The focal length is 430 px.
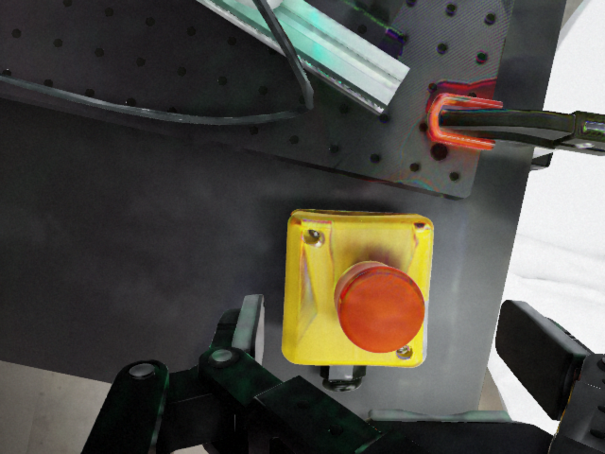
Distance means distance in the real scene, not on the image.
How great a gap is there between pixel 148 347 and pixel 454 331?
7.71 inches

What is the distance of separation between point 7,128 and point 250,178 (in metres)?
0.156

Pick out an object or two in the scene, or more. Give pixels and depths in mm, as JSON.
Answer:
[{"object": "emergency stop button", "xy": [339, 286], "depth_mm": 207}]

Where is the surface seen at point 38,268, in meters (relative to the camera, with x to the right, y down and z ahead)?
(-0.167, 0.026, 0.274)

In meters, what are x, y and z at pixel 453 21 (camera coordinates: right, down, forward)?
(0.094, -0.128, 0.270)

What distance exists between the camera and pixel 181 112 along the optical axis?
0.868 feet

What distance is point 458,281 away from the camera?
28.1 centimetres

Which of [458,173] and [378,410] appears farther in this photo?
[458,173]

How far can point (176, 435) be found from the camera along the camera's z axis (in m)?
0.102

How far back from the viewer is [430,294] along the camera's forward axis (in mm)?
280

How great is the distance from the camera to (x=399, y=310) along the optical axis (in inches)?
7.10

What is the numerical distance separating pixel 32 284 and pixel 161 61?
161mm

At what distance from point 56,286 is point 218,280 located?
10.2 centimetres

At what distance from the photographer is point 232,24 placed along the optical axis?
0.872 ft

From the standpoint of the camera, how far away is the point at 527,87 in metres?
0.284

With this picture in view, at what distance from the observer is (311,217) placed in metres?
0.222

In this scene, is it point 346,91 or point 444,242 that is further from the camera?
point 444,242

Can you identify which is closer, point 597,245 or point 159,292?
point 159,292
